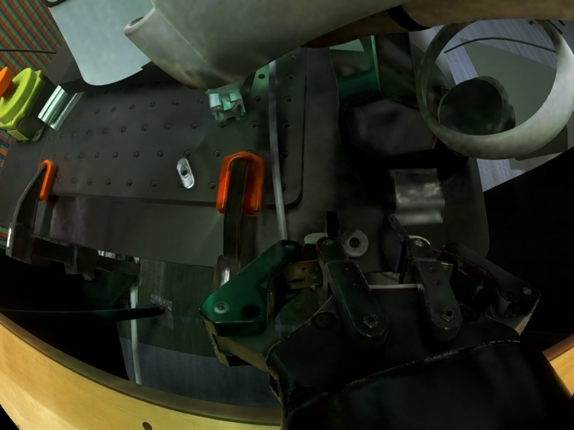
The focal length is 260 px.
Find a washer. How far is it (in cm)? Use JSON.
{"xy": [363, 248], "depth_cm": 17.4}
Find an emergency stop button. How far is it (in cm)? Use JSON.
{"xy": [33, 85], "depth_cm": 17.3}
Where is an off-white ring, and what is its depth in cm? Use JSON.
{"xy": [485, 110], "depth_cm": 12.6}
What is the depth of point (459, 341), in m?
0.07
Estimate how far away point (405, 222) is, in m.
0.18
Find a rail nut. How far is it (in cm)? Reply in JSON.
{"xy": [189, 178], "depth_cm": 17.5}
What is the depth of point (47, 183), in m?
0.16
